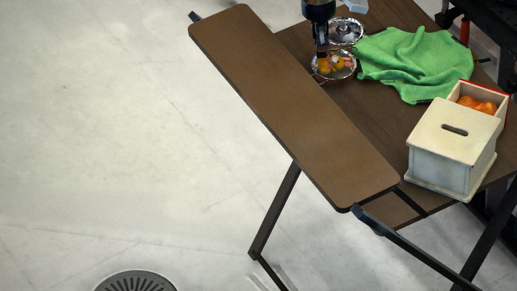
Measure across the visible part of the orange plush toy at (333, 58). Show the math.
Actual size: about 4.3 cm
Edge pixels: (331, 51), (337, 70)
Size in pixels = sqrt((337 - 331)^2 + (70 - 51)^2) = 20 px
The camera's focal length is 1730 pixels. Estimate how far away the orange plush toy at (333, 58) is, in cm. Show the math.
Depth = focal length * actual size / size in pixels = 1730 * 4.3 / 20 = 371.9 cm
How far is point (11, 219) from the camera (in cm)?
447.5
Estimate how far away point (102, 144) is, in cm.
464.8
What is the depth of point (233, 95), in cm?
475.8
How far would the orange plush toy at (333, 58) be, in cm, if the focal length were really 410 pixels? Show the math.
Depth = focal length * actual size / size in pixels = 410 * 4.3 / 20 = 88.2 cm
